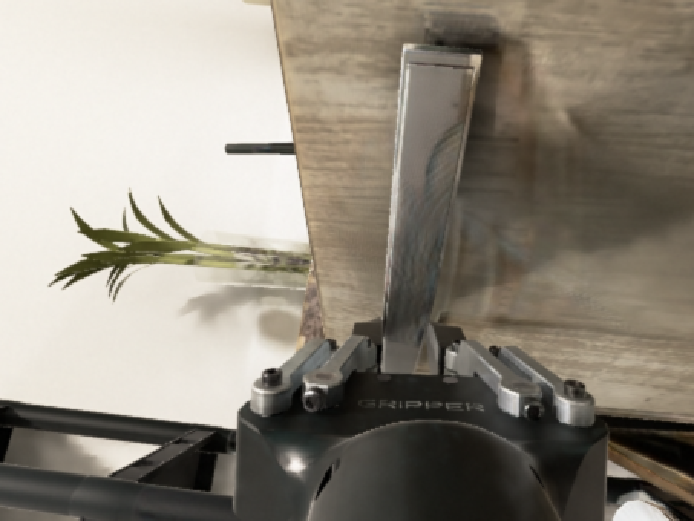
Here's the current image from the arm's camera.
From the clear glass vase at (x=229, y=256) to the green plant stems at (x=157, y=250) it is 10.4 cm.
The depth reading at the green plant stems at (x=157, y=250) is 65.6 cm.
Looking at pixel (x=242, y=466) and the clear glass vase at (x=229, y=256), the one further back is the clear glass vase at (x=229, y=256).
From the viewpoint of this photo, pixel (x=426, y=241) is 16.2 cm away.
